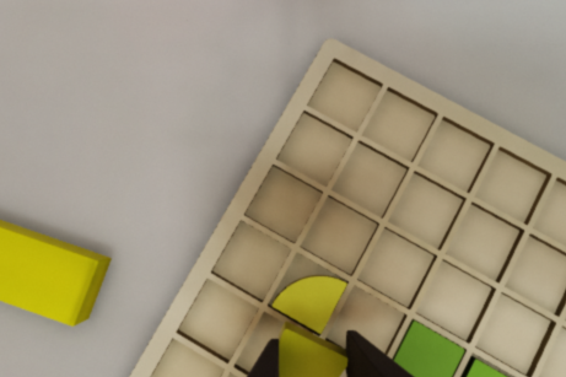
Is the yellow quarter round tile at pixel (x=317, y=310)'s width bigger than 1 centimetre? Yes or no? yes
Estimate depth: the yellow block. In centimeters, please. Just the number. 11.8
